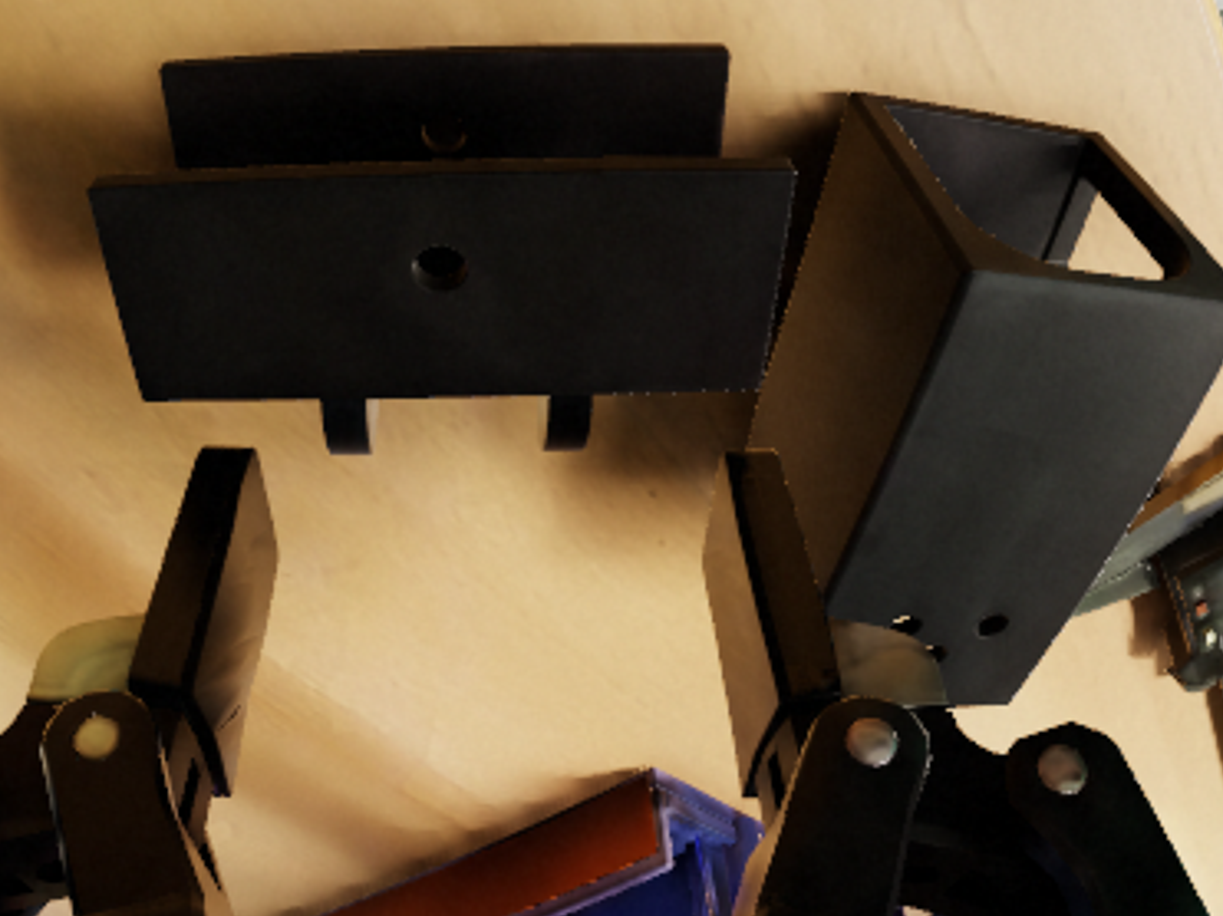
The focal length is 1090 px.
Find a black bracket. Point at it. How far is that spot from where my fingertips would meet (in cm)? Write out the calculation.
Where the fingertips would meet: at (489, 477), depth ≈ 13.7 cm
Black bracket: at (604, 281), depth ≈ 11.9 cm
Forward = object depth − fingertip depth = 11.9 − 13.7 = -1.8 cm
Right of the fingertips ≈ 1.3 cm
Down from the fingertips ≈ -2.4 cm
Straight-line distance = √(forward² + right² + down²) = √((-1.8)² + 1.3² + (-2.4)²) = 3.3 cm
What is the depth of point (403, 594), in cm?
20.4
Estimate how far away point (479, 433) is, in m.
0.180
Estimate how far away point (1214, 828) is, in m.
0.307
